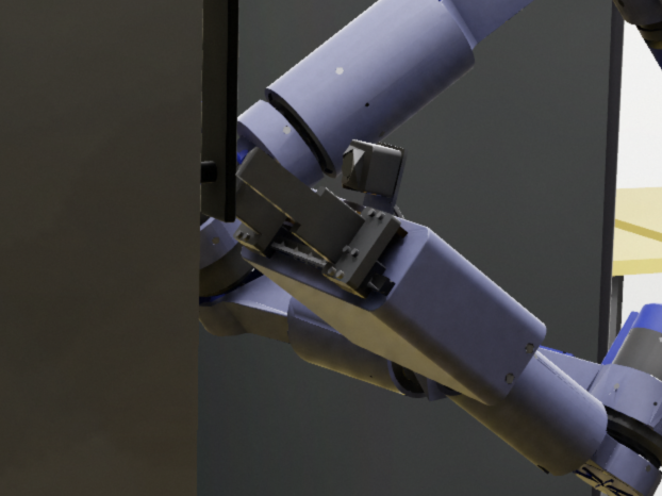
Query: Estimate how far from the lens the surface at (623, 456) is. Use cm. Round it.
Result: 103 centimeters
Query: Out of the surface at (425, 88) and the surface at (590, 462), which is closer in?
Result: The surface at (590, 462)
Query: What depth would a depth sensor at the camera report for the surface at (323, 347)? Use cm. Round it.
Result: 121 centimeters
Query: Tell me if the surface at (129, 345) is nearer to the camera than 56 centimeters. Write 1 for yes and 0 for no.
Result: 0
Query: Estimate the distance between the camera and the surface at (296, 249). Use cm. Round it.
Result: 96 centimeters
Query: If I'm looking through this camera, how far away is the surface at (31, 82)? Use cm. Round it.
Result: 82 centimeters
